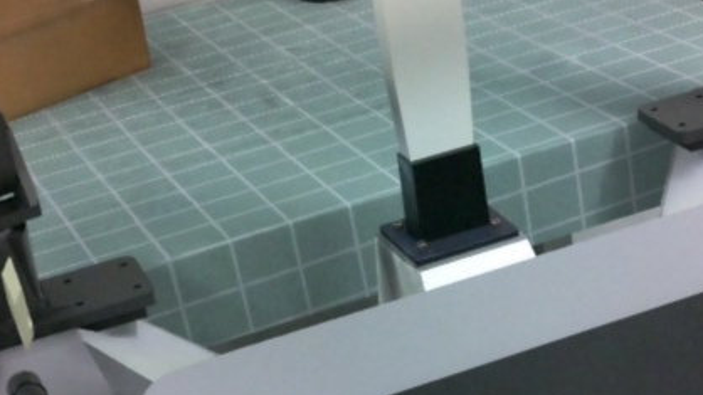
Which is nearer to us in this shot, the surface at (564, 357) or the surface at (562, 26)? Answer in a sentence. Comparing how far the surface at (564, 357) and the surface at (562, 26) are from the camera, the nearer is the surface at (564, 357).
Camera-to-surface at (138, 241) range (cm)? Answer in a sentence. In camera coordinates, the surface at (138, 241) has a depth of 117.8 cm.
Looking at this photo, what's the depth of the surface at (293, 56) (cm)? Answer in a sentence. Measured from the camera, the surface at (293, 56) is 152.1 cm away.
